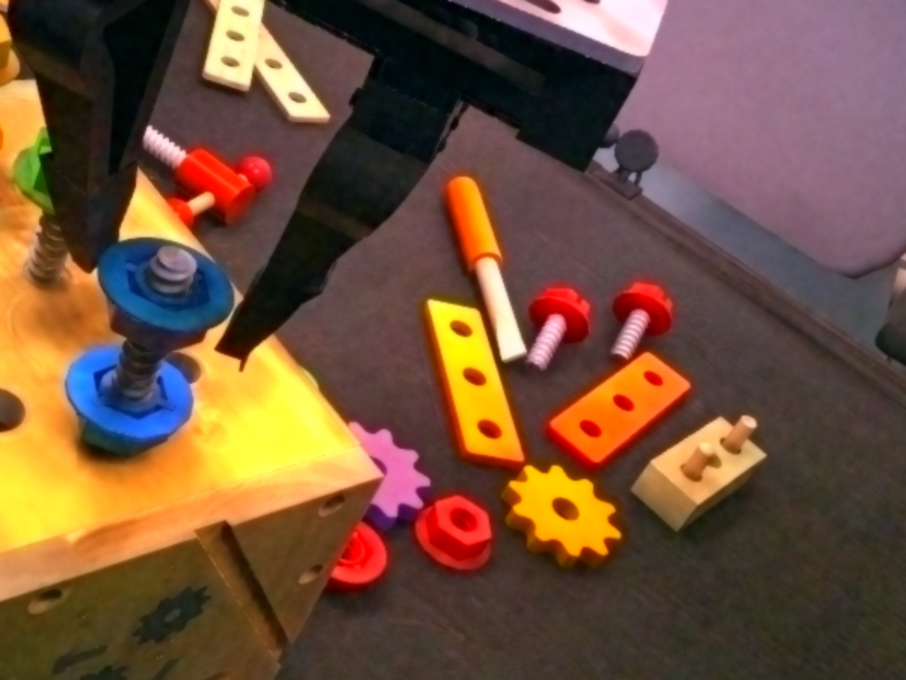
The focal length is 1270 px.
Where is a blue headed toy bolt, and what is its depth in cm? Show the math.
Position in the image: (127, 377)
Opposite edges: (113, 346), (148, 449)
Span in pixels = √((148 − 113)² + (449 − 346)²) = 109 px
Real span ≈ 3.0 cm
Depth = focal length × real span ÷ span in pixels = 1270 × 3.0 ÷ 109 = 35.0 cm
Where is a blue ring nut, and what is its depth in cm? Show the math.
Position in the image: (130, 321)
Opposite edges: (107, 306), (226, 276)
Span in pixels = √((226 − 107)² + (306 − 276)²) = 123 px
Real span ≈ 3.1 cm
Depth = focal length × real span ÷ span in pixels = 1270 × 3.1 ÷ 123 = 32.0 cm
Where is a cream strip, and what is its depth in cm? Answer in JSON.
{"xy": [243, 53], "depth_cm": 78.8}
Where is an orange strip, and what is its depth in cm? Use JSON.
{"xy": [483, 407], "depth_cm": 60.8}
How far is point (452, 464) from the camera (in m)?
0.577
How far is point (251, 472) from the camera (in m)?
0.349
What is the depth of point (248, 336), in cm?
30.3
